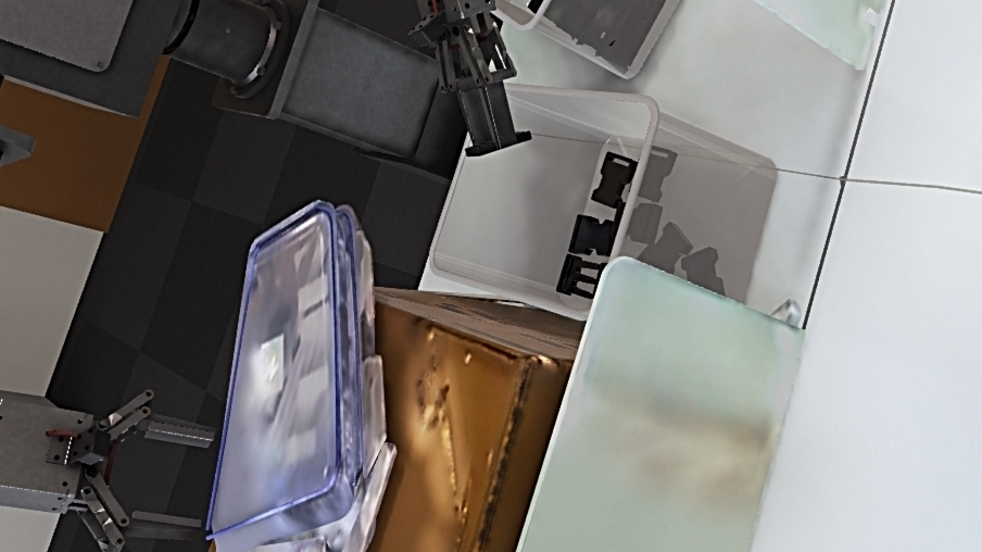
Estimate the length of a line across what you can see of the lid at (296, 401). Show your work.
Actual span ≈ 30.0 cm
Opposite edges: (275, 540), (328, 202)
Span in pixels = √((328 - 275)² + (540 - 202)²) = 342 px
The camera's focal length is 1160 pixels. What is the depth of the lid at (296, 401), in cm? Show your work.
Depth = focal length × actual span / span in pixels = 1160 × 30.0 / 342 = 101.8 cm
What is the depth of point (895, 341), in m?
1.04
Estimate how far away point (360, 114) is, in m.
1.53
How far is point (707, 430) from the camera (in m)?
1.02
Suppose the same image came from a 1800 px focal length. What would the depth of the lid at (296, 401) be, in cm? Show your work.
Depth = focal length × actual span / span in pixels = 1800 × 30.0 / 342 = 157.9 cm
